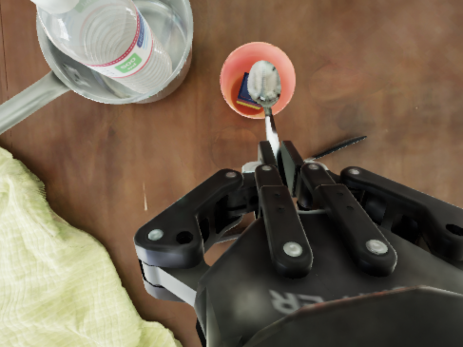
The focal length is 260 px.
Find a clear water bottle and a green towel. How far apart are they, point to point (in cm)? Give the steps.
Clear water bottle: at (120, 35), depth ~ 17.9 cm
Green towel: at (41, 267), depth ~ 31.8 cm
Offset in the image plane ~ 27.5 cm
Depth offset = 31.8 - 17.9 = 13.9 cm
Straight-line distance = sqrt(offset in the image plane**2 + depth offset**2) = sqrt(27.5**2 + 13.9**2) = 30.8 cm
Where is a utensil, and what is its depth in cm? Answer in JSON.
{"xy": [260, 88], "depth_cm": 22.2}
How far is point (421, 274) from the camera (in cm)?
7.5
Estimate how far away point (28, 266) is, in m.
0.321
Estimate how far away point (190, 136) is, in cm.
34.5
